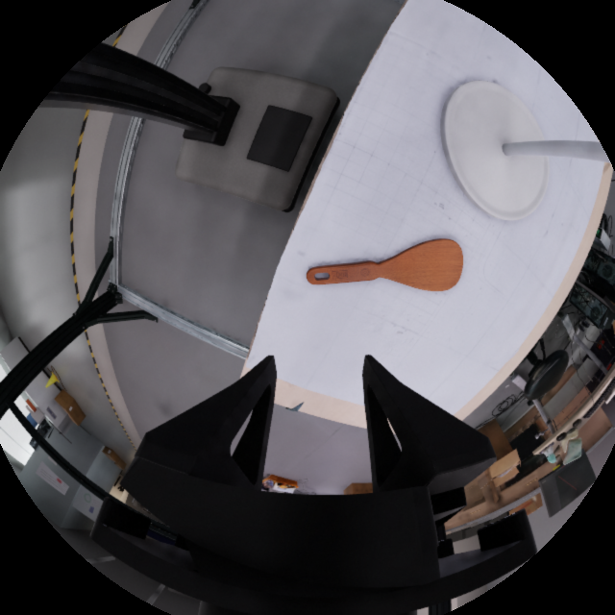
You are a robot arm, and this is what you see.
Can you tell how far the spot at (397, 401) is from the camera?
About 6.4 centimetres.

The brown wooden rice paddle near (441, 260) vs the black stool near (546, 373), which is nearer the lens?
Going with the brown wooden rice paddle.

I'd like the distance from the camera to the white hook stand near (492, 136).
17.5 centimetres from the camera.

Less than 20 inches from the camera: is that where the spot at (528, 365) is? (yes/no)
no

